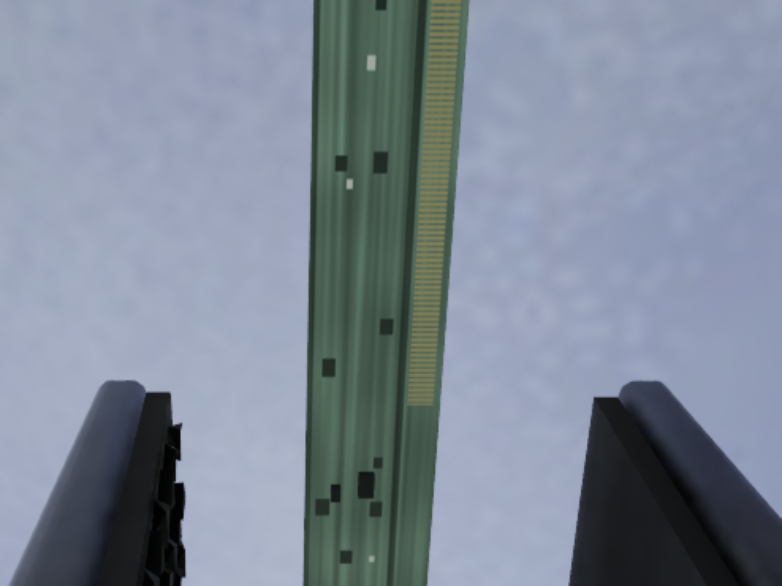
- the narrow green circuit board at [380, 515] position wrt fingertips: 0.1 centimetres to the right, then 0.4 centimetres down, then 0.6 centimetres forward
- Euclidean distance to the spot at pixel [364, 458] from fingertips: 0.6 centimetres
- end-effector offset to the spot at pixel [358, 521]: 0.1 centimetres to the left, then 0.5 centimetres down, then 0.6 centimetres forward
